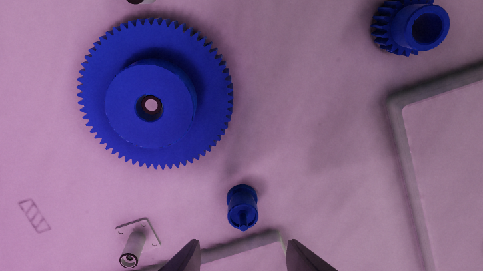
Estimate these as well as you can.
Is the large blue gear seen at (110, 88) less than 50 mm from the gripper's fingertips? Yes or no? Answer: no
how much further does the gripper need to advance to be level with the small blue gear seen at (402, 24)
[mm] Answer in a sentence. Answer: The remaining forward travel before the fingers are even with the small blue gear seen at (402, 24) is 39 mm.
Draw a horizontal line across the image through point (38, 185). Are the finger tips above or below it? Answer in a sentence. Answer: The finger tips appear below point (38, 185) in the image.
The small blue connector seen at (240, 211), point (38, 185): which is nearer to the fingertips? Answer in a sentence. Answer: Comparing distances from the fingertips to the small blue connector seen at (240, 211) and to point (38, 185), the shorter one belongs to the small blue connector seen at (240, 211).
